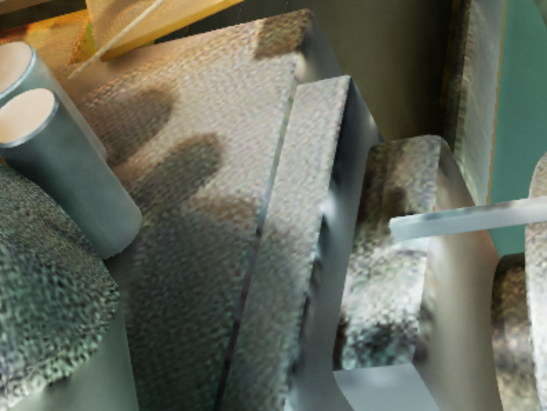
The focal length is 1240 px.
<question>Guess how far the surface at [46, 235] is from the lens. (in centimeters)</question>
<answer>23.2 cm</answer>
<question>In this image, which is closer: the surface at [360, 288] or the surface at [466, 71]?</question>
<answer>the surface at [360, 288]</answer>
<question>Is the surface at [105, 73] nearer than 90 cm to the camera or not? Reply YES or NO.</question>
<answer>YES</answer>
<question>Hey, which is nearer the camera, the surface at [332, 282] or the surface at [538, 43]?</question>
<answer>the surface at [332, 282]</answer>
